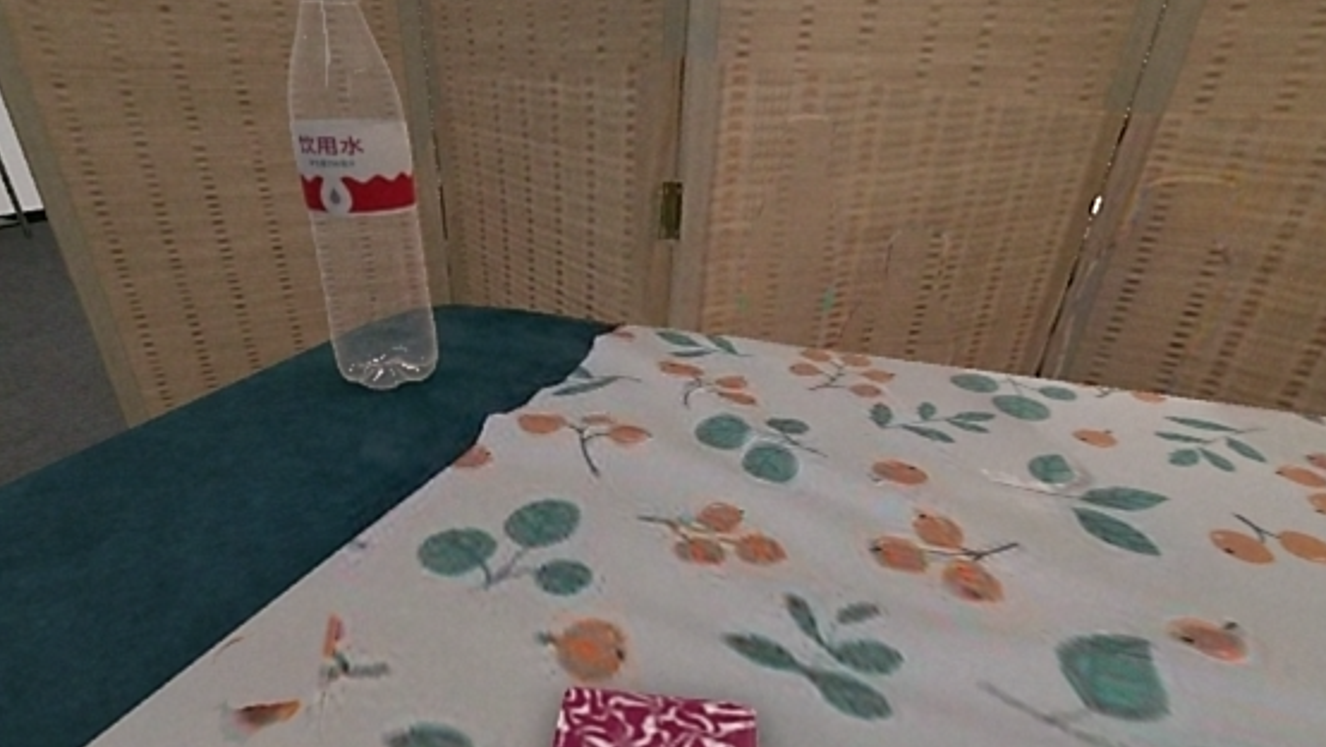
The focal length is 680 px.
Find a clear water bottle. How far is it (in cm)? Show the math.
Position in the image: (360, 164)
Opposite edges: (304, 196), (414, 178)
Size in the image = √((414 - 304)² + (196 - 178)²) = 111 px
True size ≈ 5.9 cm
Distance from the camera = focal length × true size / size in the image = 680 × 5.9 / 111 = 36.1 cm
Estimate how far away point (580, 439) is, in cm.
36.3
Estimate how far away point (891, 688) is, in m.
0.217
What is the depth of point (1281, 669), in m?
0.225
